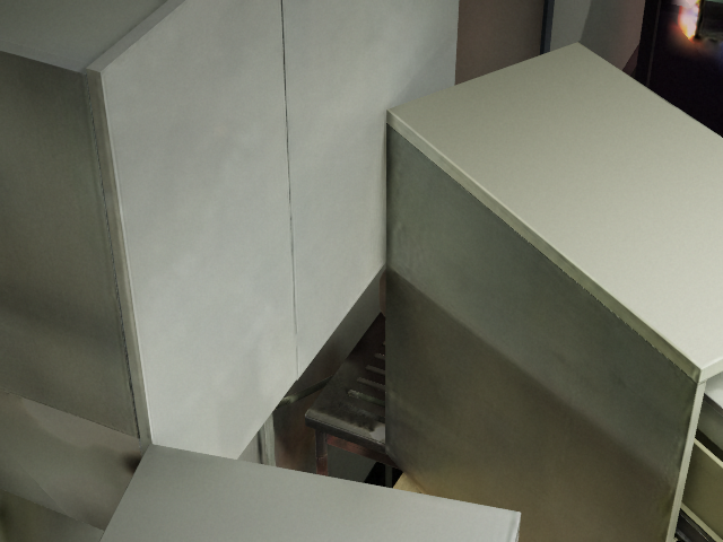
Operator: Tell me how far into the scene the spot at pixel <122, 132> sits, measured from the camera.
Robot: around 1.47 metres
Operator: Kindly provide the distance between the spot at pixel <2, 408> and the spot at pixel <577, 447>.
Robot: around 0.81 metres
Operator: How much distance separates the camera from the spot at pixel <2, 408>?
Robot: around 1.84 metres
